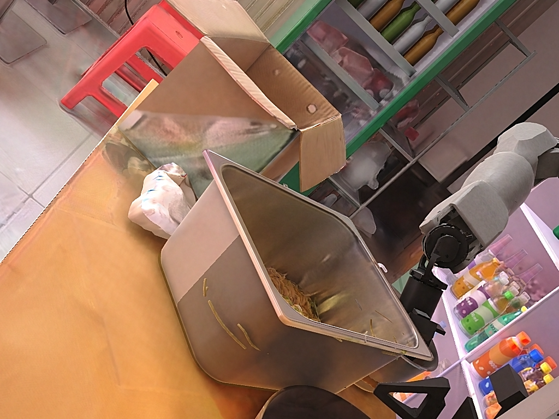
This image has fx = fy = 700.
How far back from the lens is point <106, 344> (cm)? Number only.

71.0

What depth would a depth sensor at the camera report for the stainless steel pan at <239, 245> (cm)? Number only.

77.6

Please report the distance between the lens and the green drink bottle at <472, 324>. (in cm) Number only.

241.7

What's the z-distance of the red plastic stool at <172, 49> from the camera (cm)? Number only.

257.7

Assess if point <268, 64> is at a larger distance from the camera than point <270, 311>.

yes

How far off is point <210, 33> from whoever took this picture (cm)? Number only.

102.8

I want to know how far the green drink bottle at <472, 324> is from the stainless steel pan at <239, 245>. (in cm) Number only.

182.6

